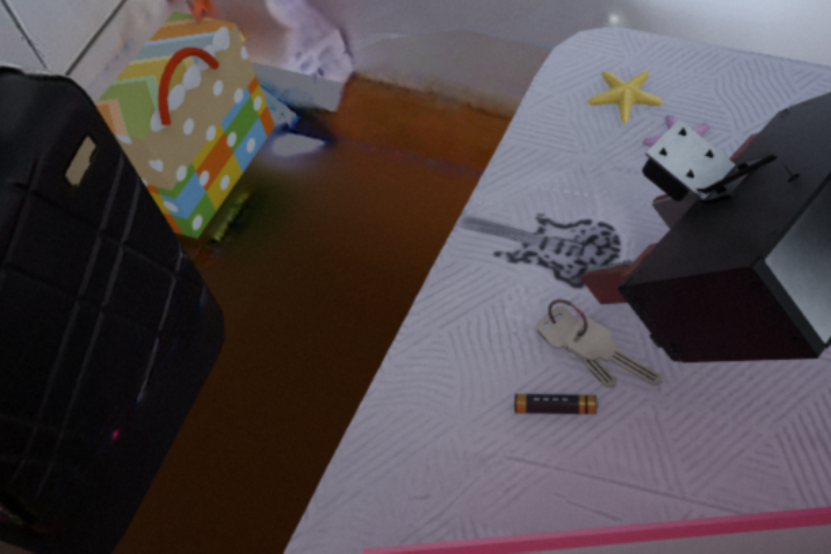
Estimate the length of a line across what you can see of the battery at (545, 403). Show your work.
Actual size: about 4.4 cm
Edge pixels: (514, 403), (598, 403)
Size in the image = 598 - 514 = 84 px
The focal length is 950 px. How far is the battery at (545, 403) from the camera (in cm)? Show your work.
Distance from the camera = focal length * actual size / size in the image = 950 * 4.4 / 84 = 49.8 cm
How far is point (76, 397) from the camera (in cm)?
92.8
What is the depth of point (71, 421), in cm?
92.4
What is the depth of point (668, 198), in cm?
52.2
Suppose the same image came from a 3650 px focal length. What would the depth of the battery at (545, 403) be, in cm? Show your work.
Distance from the camera = focal length * actual size / size in the image = 3650 * 4.4 / 84 = 191.2 cm
